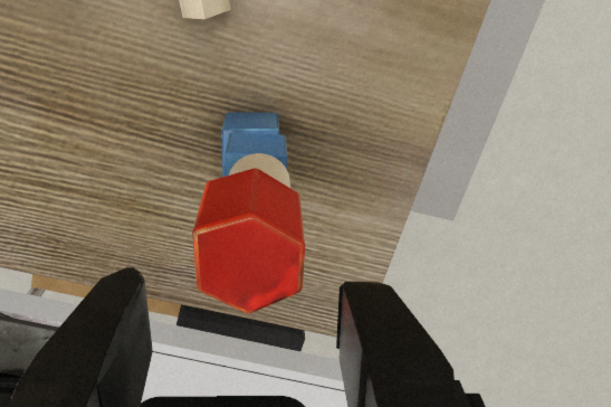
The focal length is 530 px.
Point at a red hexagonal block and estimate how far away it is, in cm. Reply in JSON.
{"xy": [258, 248], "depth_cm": 17.8}
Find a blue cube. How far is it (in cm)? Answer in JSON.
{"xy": [271, 148], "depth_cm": 25.2}
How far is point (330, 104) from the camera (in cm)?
29.6
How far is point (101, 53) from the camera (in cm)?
28.6
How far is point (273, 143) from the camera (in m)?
0.257
